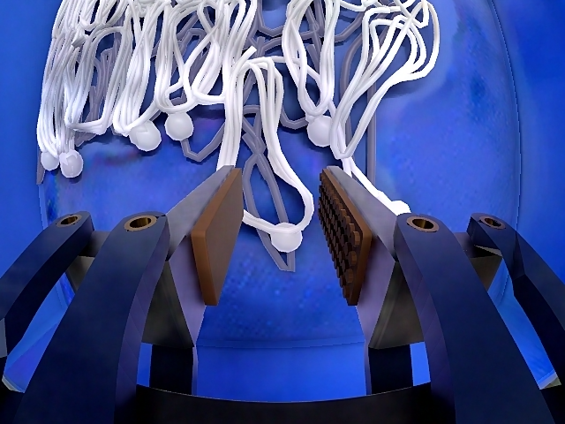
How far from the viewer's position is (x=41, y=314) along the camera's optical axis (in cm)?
12.3

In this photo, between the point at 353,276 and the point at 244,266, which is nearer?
the point at 353,276

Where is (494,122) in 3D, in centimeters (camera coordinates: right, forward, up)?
(15.0, 13.0, 6.3)

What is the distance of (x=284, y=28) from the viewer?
0.362 feet

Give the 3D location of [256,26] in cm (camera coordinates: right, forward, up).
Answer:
(-1.5, 11.7, 10.4)

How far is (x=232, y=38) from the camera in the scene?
11.0cm

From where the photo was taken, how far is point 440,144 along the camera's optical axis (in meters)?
0.13

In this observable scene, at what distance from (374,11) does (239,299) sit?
18.9 cm

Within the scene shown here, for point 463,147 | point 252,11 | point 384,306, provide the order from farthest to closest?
point 463,147, point 252,11, point 384,306

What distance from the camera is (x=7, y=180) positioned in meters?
0.10

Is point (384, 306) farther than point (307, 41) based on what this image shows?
No

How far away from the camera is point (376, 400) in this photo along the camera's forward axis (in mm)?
17

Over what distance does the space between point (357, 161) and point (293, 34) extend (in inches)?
3.03

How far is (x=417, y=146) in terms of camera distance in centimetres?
13.3

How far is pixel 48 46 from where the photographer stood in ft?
0.36

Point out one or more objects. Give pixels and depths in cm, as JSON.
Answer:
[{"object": "white looped cord", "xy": [235, 113], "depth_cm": 12.0}]

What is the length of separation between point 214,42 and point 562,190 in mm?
234

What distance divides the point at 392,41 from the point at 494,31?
0.11 meters
